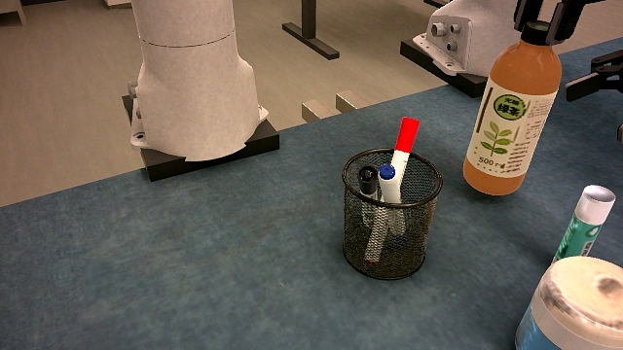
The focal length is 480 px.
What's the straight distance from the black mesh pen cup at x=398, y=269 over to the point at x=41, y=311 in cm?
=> 33.0
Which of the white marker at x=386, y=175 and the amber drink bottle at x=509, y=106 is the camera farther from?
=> amber drink bottle
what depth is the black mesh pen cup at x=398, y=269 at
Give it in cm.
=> 46.6
